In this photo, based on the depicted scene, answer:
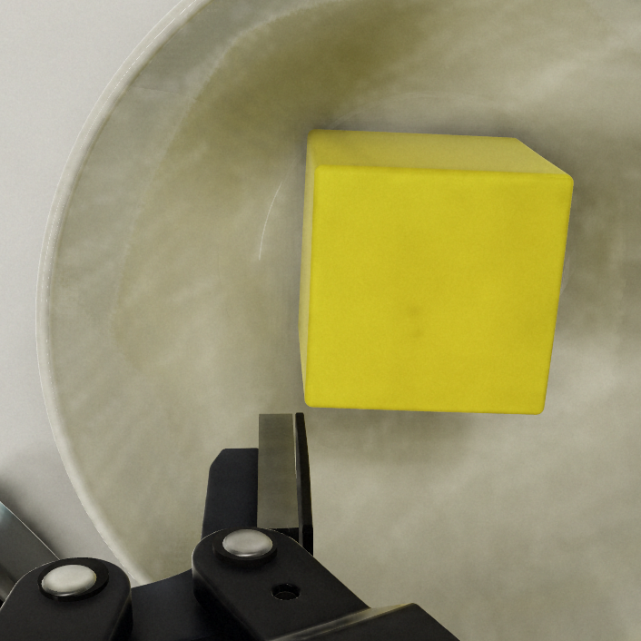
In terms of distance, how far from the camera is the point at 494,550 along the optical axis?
0.243m

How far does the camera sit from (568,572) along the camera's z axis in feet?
0.762

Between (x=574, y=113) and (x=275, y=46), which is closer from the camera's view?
(x=275, y=46)

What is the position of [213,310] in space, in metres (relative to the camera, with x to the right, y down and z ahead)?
(-0.025, -0.002, 0.250)

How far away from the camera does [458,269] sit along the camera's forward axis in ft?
0.689

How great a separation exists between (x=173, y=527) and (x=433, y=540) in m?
0.065

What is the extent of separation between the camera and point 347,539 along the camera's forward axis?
0.801 ft

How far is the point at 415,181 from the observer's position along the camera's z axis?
204 mm

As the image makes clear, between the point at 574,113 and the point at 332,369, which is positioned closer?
the point at 332,369

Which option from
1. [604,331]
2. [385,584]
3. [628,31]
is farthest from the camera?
[604,331]

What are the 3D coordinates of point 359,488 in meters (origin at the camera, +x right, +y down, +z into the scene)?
(0.009, 0.040, 0.255)

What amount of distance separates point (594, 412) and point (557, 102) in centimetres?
7.2

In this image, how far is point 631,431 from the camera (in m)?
0.246

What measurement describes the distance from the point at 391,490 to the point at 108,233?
0.314 ft

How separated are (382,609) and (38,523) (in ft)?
0.679

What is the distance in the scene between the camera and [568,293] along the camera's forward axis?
263mm

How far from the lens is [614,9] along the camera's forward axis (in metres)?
0.209

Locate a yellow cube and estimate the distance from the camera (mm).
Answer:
(463, 258), 209 mm
